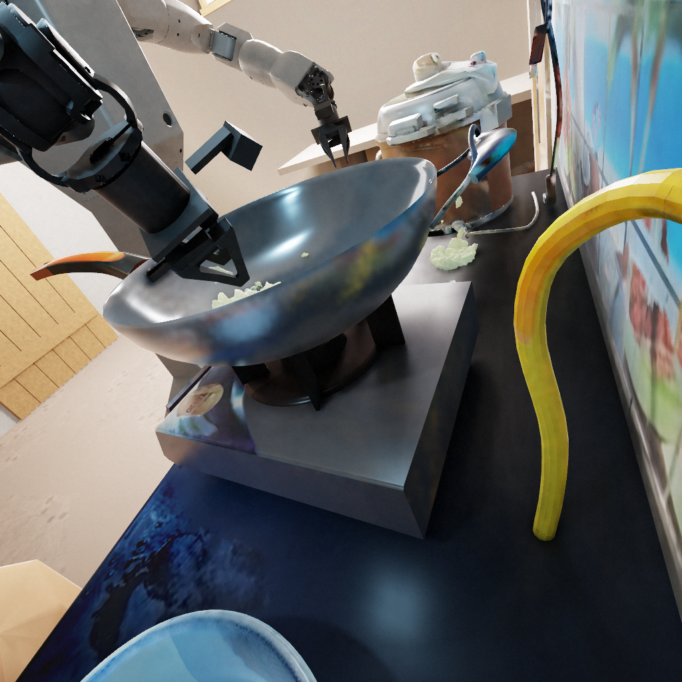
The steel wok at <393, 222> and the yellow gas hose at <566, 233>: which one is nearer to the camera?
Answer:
The yellow gas hose is closer to the camera.
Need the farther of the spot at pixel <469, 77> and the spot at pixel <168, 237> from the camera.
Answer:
The spot at pixel <469, 77>, by depth.
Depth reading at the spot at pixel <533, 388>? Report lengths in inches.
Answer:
I'd estimate 9.9 inches.
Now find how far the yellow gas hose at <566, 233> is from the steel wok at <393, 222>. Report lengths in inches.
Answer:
Close to 4.3 inches.
